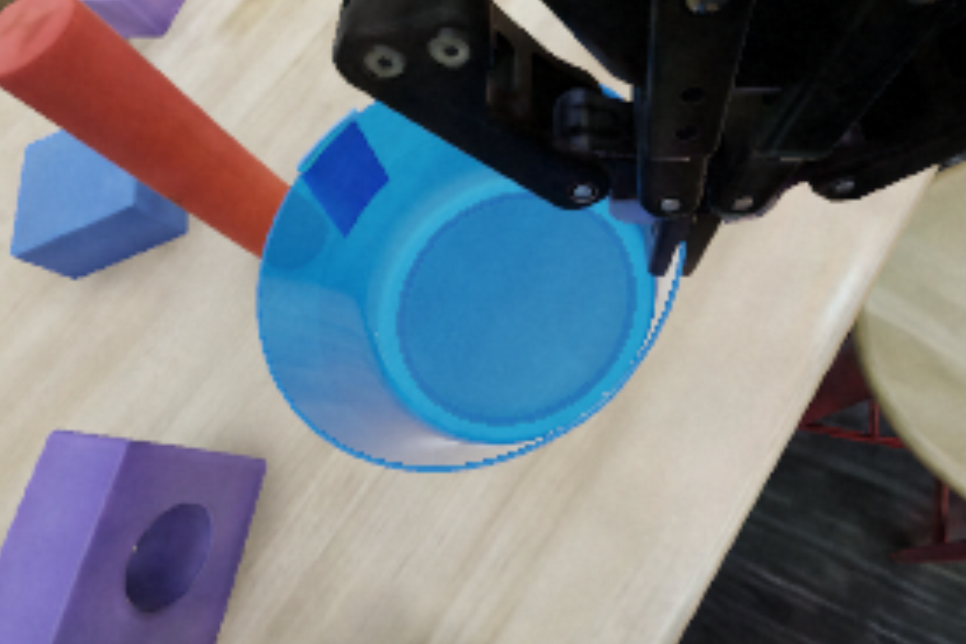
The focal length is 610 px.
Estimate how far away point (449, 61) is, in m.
0.086
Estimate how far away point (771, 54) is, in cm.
9.1
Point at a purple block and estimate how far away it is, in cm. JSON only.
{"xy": [64, 638], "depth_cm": 19.0}
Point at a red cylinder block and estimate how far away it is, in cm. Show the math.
Location: (159, 145)
Opposite edges: (111, 160), (167, 77)
Apparent span = sqrt((167 - 111)^2 + (160 - 77)^2) = 100 px
Actual span: about 3.6 cm
Depth = focal length * actual span / apparent span = 610 * 3.6 / 100 = 22.0 cm
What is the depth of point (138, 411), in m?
0.305
